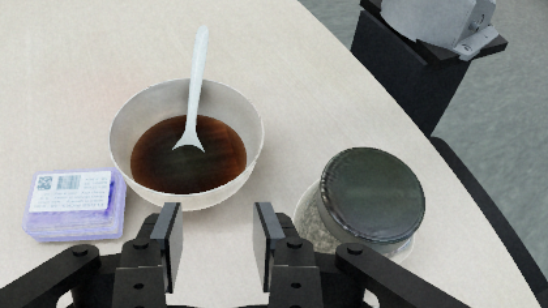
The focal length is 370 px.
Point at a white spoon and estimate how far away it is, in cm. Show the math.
Location: (202, 38)
Edges: (189, 144), (198, 27)
Apparent size = sqrt((198 - 189)**2 + (144 - 27)**2) = 117 px
Physical size ~ 10.4 cm
Distance from the camera = focal length * physical size / apparent size = 370 * 10.4 / 117 = 32.9 cm
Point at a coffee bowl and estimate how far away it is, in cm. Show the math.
Location: (206, 182)
Edges: (108, 144), (263, 144)
Apparent size = 263 - 108 = 155 px
Physical size ~ 11.7 cm
Distance from the camera = focal length * physical size / apparent size = 370 * 11.7 / 155 = 27.9 cm
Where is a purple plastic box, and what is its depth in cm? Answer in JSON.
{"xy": [67, 192], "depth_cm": 27.0}
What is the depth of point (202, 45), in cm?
30.9
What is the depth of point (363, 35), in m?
0.52
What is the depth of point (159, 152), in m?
0.30
